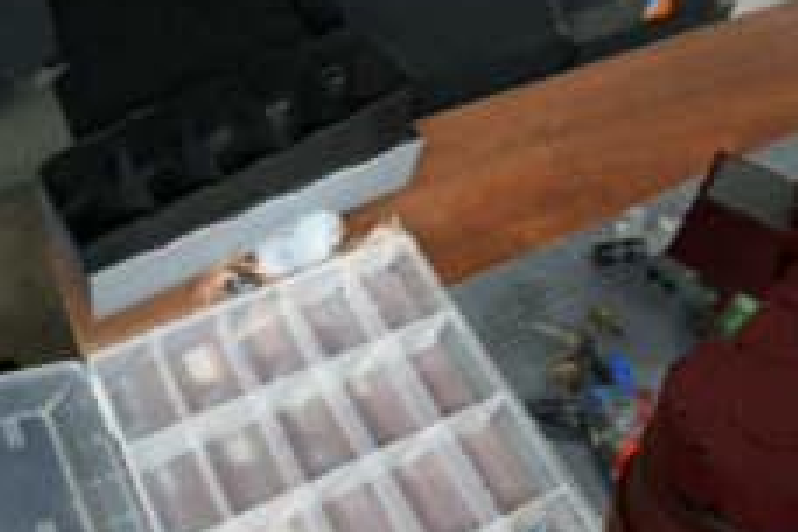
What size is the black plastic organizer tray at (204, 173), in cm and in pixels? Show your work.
True size ≈ 28.2 cm
Opposite edges: (53, 244), (416, 85)
Size in pixels = sqrt((416 - 53)^2 + (244 - 85)^2) = 396 px
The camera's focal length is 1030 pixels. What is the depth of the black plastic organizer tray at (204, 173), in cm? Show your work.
Depth = focal length * true size / size in pixels = 1030 * 28.2 / 396 = 73.3 cm
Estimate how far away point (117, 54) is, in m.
0.975
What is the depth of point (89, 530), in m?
0.594
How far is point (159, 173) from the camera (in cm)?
78.4
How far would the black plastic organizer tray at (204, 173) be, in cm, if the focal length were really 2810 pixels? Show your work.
Depth = focal length * true size / size in pixels = 2810 * 28.2 / 396 = 200.1 cm
